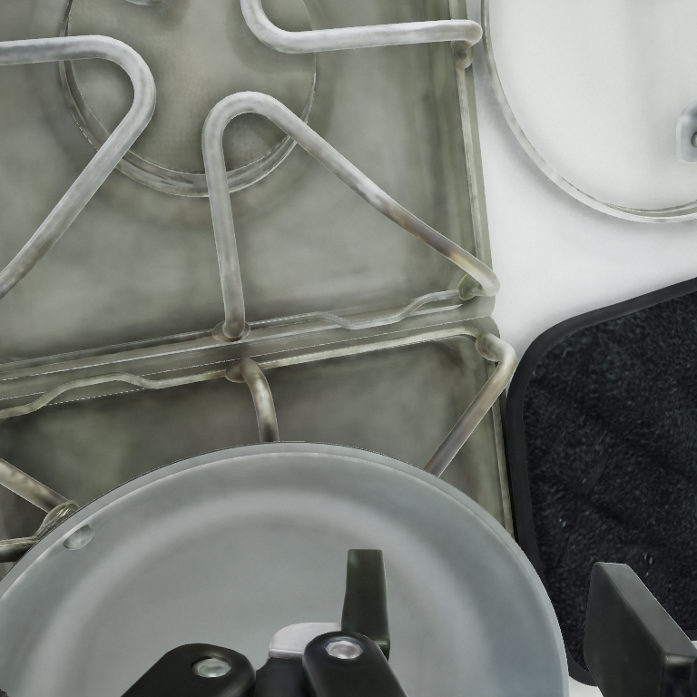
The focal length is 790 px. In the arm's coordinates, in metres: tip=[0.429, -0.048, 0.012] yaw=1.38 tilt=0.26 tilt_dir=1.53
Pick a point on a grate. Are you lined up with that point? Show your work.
Grate: at (491, 390)
Where the gripper would land: (350, 465)
Gap right in the image ≈ 0.063 m
Gap up in the image ≈ 0.020 m
Image right, in the arm's axes = (cos(yaw), sin(yaw)) = (cos(1.38), sin(1.38)) = (0.190, 0.982)
Image up, in the arm's axes = (-sin(yaw), cos(yaw)) = (-0.982, 0.190)
Move = gap right × image right + gap up × image up = 0.063 × (0.190, 0.982) + 0.020 × (-0.982, 0.190) = (-0.008, 0.066) m
Target = tip + move = (0.429, -0.048) + (-0.008, 0.066) = (0.421, 0.018) m
Distance to move = √((-0.008)² + 0.066²) = 0.066 m
Lined up (within 0.02 m)? 0.066 ≥ 0.02, so no
